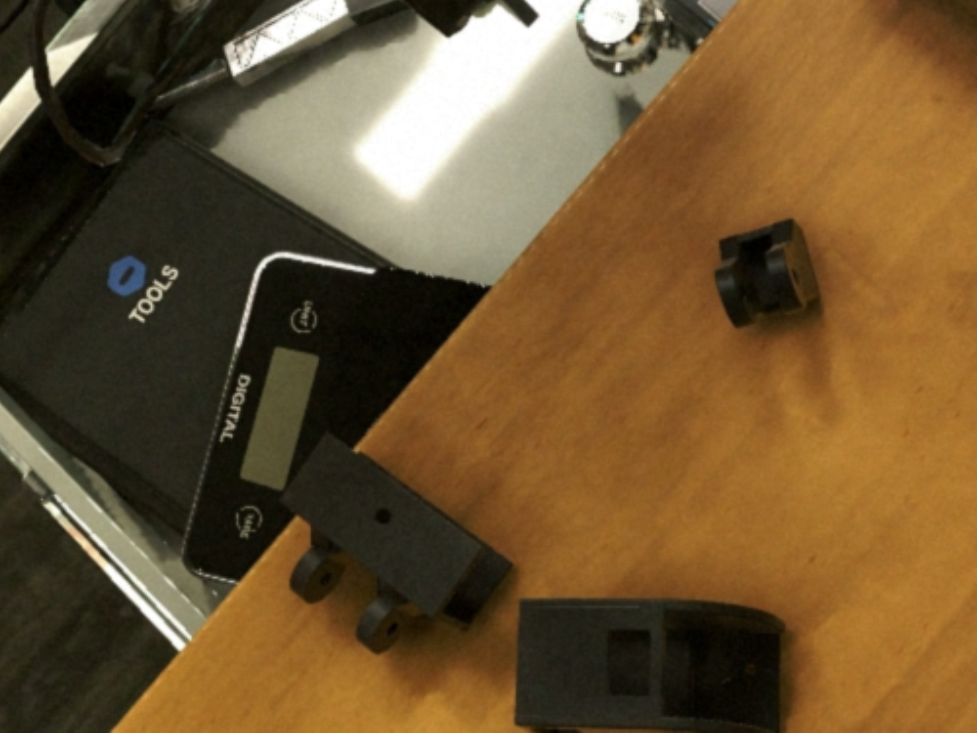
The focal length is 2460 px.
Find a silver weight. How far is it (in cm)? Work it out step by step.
Pixel: (624, 42)
Edges: (598, 70), (662, 5)
Span in the image = sqrt((662 - 598)^2 + (70 - 5)^2) = 91 px
Real span ≈ 3.9 cm
Distance = focal length * real span / span in the image = 2460 * 3.9 / 91 = 105.4 cm
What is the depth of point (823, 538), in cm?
85.7
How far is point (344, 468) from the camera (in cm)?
90.1
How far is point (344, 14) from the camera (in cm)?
116.2
